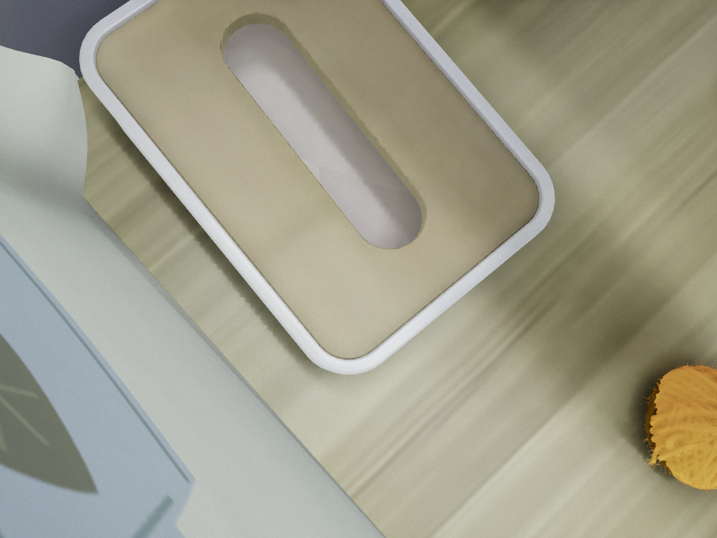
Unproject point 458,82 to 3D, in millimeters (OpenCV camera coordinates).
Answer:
(43, -80, 284)

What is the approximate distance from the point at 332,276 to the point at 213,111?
84 mm

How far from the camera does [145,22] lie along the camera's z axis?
0.914 feet

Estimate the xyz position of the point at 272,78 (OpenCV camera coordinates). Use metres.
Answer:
(-0.043, -0.096, 0.335)

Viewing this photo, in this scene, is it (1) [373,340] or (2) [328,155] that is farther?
(2) [328,155]

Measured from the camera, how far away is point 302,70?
1.104 ft

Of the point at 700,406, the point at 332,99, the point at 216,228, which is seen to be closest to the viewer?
the point at 216,228

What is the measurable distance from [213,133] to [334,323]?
0.304ft

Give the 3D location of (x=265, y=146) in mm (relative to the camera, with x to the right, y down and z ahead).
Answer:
(-39, -51, 275)

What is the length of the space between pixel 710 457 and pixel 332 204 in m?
0.198

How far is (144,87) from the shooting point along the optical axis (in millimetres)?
275

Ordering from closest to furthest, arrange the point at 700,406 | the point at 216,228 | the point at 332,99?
the point at 216,228 → the point at 700,406 → the point at 332,99

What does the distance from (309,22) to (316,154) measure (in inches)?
2.64

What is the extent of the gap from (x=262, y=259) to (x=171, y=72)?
0.287 ft

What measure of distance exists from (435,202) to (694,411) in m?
0.148

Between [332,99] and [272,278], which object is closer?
[272,278]

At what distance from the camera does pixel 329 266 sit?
0.270m

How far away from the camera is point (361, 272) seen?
0.271 m

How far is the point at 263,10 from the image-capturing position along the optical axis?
11.17 inches

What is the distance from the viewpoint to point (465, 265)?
0.902 feet

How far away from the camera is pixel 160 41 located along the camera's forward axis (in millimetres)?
278

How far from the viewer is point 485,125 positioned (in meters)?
0.284
